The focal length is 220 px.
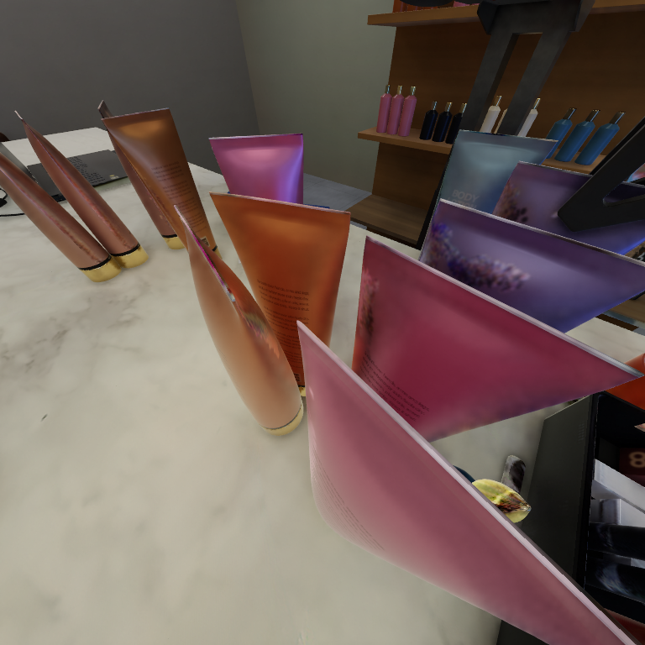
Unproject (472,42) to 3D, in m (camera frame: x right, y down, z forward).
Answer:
(0.668, -1.247, 0.980)

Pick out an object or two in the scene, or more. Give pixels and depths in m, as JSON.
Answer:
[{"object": "pink lotion tube", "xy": [444, 322], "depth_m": 0.069}]

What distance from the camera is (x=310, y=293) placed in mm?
129

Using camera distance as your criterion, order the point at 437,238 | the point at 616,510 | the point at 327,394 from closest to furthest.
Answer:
the point at 327,394 → the point at 437,238 → the point at 616,510

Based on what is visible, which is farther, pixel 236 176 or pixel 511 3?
pixel 511 3

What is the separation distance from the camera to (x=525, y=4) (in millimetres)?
429

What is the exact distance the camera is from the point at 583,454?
158 millimetres

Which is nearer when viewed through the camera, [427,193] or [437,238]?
[437,238]

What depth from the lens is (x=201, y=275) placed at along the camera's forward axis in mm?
88

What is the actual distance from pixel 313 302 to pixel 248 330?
0.067m

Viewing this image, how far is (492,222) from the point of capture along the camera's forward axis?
3.58 inches

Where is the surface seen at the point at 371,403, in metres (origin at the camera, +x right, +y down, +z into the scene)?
(0.010, 0.017, 0.045)

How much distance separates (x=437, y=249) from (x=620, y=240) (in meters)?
0.095

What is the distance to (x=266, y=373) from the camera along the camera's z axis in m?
0.103

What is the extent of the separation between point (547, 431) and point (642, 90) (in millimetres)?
1476

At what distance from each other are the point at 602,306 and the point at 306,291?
0.399 ft

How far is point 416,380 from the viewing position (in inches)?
3.27

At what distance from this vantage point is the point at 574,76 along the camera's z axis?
2.863 ft
